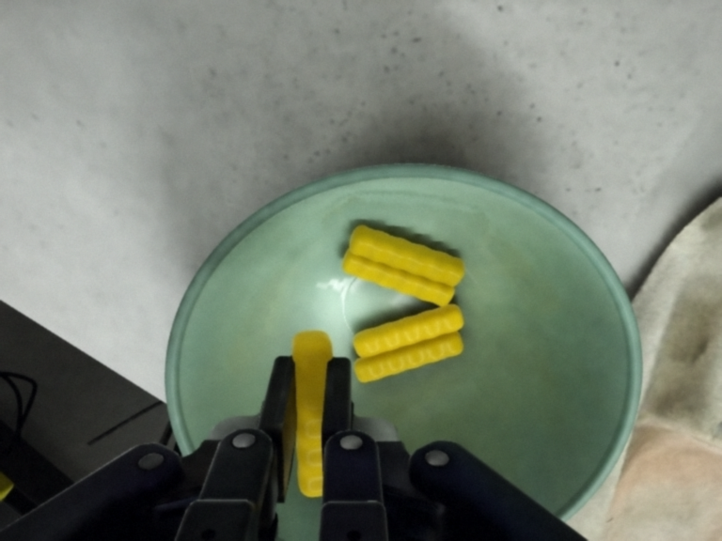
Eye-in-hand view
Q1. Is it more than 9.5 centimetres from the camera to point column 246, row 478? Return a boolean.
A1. True

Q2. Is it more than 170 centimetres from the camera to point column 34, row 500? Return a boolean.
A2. False

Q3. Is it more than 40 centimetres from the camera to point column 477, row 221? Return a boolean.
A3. False

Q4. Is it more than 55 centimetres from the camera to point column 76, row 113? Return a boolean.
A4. False

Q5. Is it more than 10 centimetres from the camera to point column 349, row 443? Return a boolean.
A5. True

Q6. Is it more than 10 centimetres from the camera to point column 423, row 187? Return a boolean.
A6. True

